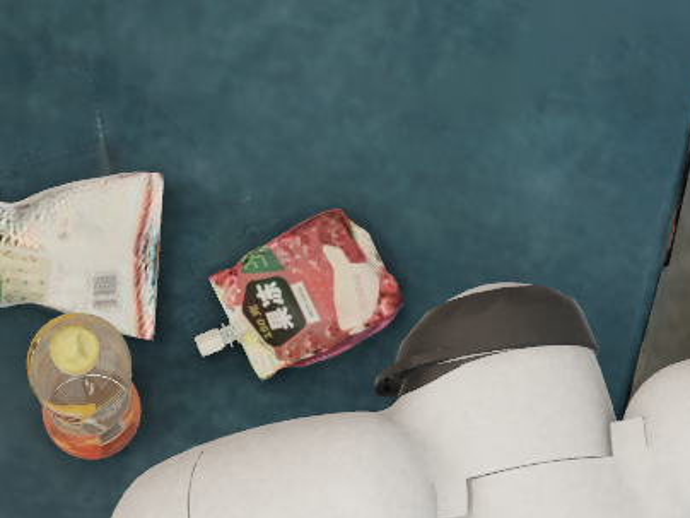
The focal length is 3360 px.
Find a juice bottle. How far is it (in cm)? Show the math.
Location: (74, 412)
Opposite edges: (37, 397), (131, 374)
Size in the image = √((131 − 37)² + (397 − 374)²) = 97 px
Physical size ≈ 6.1 cm
Depth = focal length × physical size ÷ size in the image = 3360 × 6.1 ÷ 97 = 211.3 cm
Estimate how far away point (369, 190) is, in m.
2.382
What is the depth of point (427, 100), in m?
2.401
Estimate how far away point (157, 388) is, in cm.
233.7
